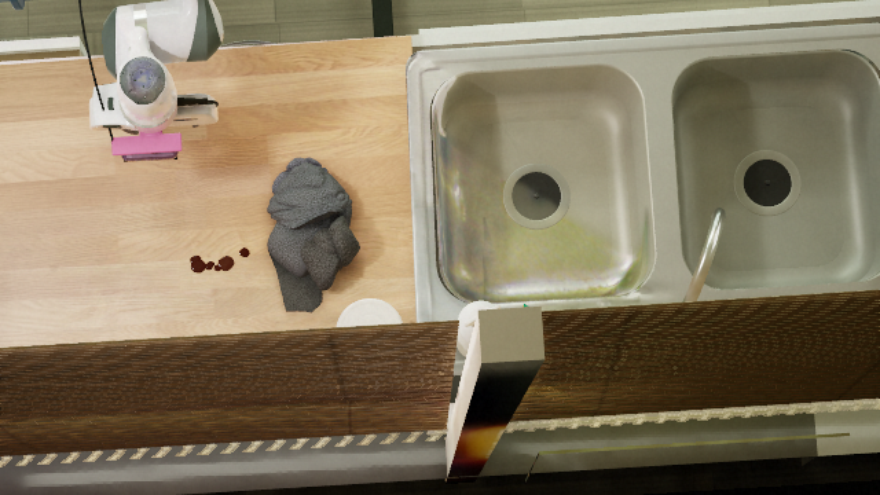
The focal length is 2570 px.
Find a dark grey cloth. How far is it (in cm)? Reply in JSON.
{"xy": [314, 266], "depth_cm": 414.9}
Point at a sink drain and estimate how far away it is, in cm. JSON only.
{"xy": [536, 194], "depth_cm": 436.7}
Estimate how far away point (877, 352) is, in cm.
342.8
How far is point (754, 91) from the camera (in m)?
4.403
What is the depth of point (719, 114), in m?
4.406
